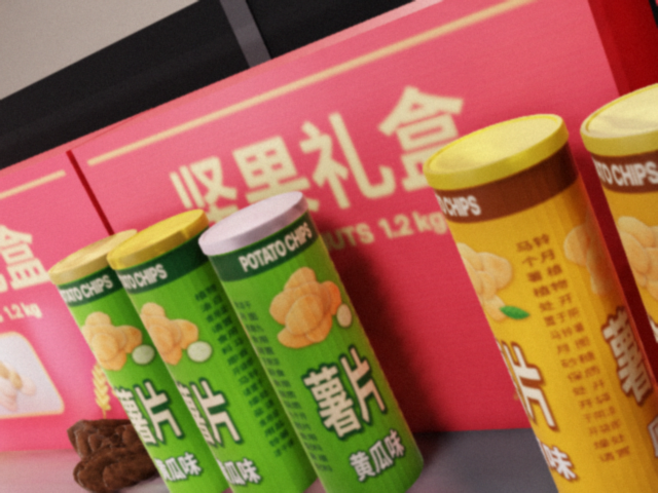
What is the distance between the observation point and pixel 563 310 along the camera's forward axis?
0.430 metres

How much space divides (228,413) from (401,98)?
0.809 feet

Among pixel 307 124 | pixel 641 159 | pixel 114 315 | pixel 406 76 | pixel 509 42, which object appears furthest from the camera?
pixel 114 315

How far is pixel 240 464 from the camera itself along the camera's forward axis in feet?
2.005

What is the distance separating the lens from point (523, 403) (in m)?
0.476

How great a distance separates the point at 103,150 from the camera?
2.178 feet

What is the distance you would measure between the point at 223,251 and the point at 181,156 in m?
0.132

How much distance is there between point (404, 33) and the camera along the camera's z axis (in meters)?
0.492

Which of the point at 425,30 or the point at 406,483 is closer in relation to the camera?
the point at 425,30

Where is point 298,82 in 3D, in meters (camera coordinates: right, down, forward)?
(-0.019, -0.103, 0.544)

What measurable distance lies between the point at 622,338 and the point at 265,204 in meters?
0.240

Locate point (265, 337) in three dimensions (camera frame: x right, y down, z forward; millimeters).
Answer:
(-39, 57, 539)

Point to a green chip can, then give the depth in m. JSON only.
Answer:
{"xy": [329, 357], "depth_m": 0.539}

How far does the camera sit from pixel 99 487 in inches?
29.22

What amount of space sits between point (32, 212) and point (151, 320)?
222 millimetres

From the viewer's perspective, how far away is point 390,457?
0.563 metres

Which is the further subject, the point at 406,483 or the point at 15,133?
the point at 15,133

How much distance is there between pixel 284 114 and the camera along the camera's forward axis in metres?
0.561
